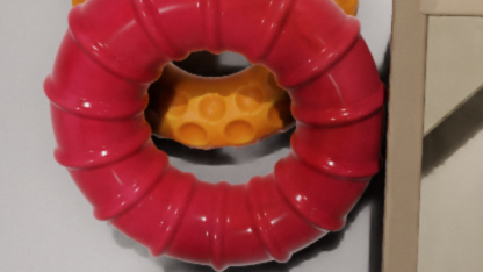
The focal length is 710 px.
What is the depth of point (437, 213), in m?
0.23
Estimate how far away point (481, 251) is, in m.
0.23
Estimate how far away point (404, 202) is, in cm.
17.7
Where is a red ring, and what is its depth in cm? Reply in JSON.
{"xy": [128, 179], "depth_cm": 19.8}
